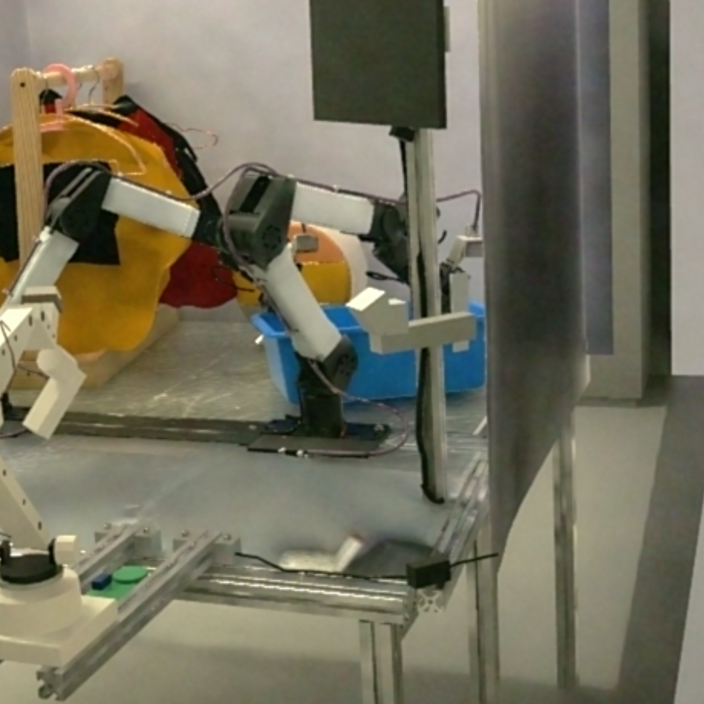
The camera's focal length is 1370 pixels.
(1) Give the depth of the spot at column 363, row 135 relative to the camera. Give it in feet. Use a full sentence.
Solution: The z-distance from the camera to the spot at column 363, row 135 is 9.2 ft.
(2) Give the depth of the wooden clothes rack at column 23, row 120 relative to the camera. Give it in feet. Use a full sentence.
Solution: The z-distance from the camera to the wooden clothes rack at column 23, row 120 is 7.9 ft.
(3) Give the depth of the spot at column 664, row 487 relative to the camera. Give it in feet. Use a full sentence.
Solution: The z-distance from the camera to the spot at column 664, row 487 is 13.3 ft.
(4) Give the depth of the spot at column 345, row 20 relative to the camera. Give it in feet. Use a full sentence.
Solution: The z-distance from the camera to the spot at column 345, row 20 is 5.4 ft.
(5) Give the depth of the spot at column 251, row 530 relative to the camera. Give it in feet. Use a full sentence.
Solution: The z-distance from the camera to the spot at column 251, row 530 is 5.9 ft.
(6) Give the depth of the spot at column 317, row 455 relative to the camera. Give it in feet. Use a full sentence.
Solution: The z-distance from the camera to the spot at column 317, row 455 is 6.7 ft.
